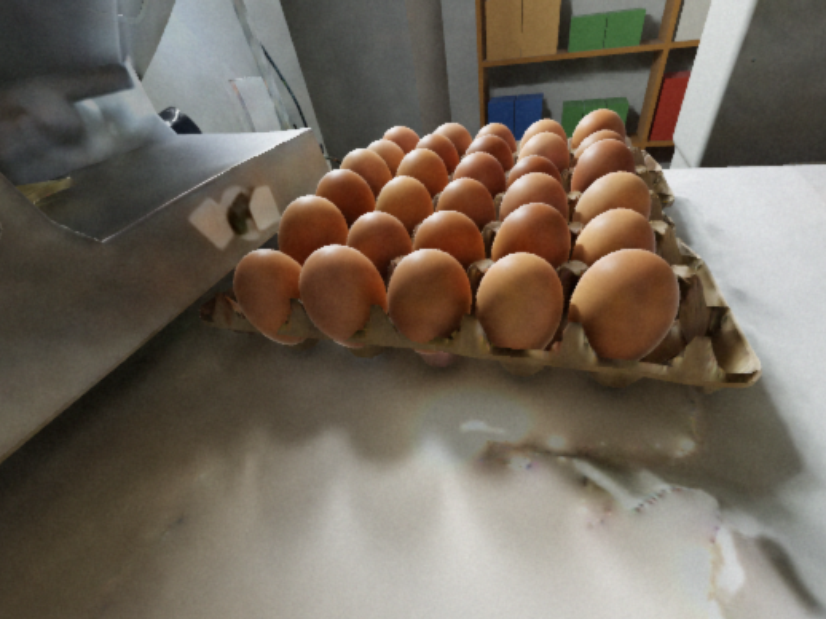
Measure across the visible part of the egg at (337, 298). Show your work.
Actual size ≈ 4.5 cm
Endpoints: (317, 328), (366, 258)
Apparent size = √((366 − 317)² + (328 − 258)²) = 85 px
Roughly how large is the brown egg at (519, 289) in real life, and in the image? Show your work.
Actual size ≈ 4.4 cm
Endpoints: (516, 349), (522, 252)
Apparent size = √((522 − 516)² + (349 − 252)²) = 97 px
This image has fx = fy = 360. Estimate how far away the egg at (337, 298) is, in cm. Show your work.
Distance from the camera = focal length × actual size / apparent size = 360 × 4.5 / 85 = 19.1 cm
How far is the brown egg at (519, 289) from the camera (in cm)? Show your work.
Distance from the camera = focal length × actual size / apparent size = 360 × 4.4 / 97 = 16.3 cm
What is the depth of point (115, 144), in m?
0.331
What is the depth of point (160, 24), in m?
0.346
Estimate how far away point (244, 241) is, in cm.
27.1
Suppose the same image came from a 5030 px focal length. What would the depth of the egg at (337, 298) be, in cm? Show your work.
Distance from the camera = focal length × actual size / apparent size = 5030 × 4.5 / 85 = 266.3 cm
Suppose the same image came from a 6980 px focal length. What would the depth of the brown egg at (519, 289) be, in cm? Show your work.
Distance from the camera = focal length × actual size / apparent size = 6980 × 4.4 / 97 = 316.6 cm
